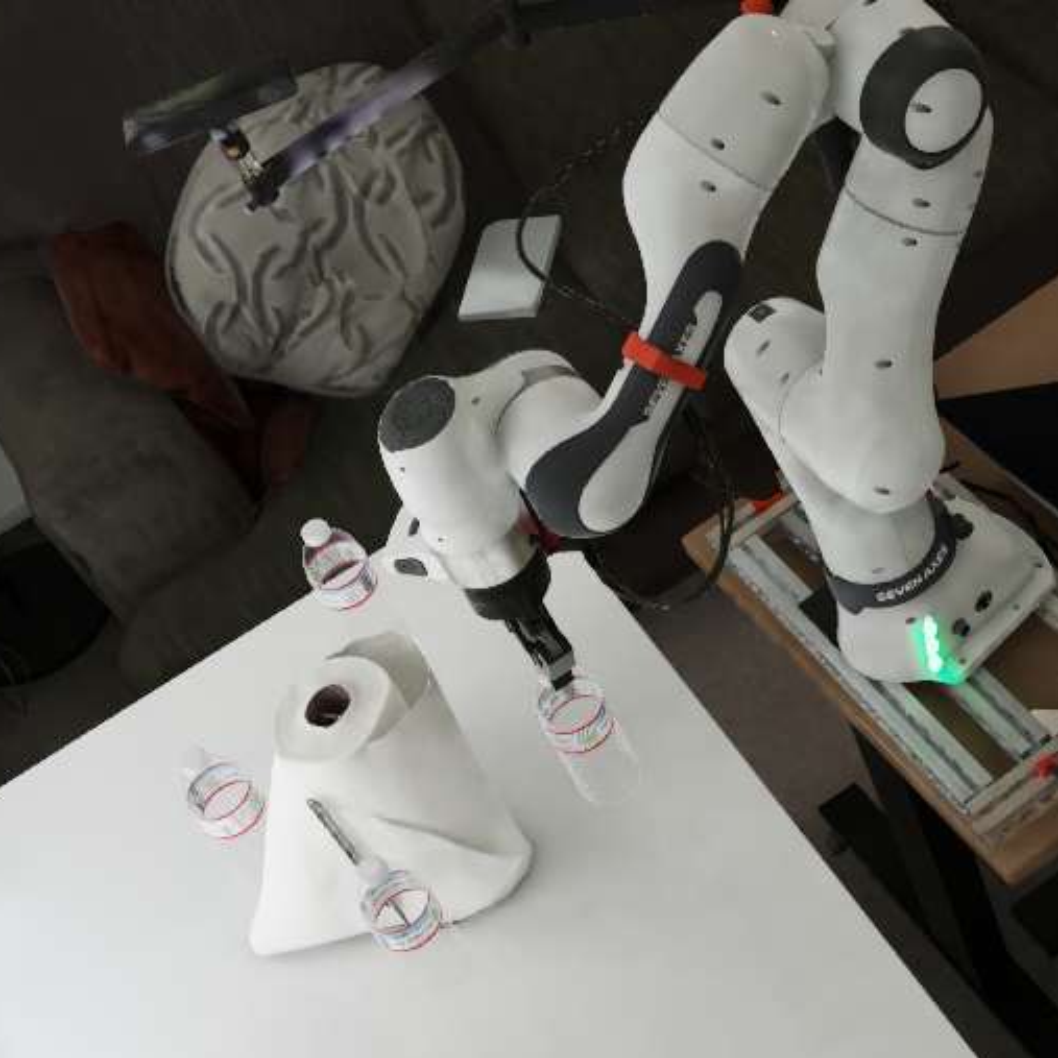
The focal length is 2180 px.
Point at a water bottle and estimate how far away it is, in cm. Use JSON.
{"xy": [330, 566], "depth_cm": 220.8}
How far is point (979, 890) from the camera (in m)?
2.48
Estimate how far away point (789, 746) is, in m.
3.05
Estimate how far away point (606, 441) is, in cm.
167.7
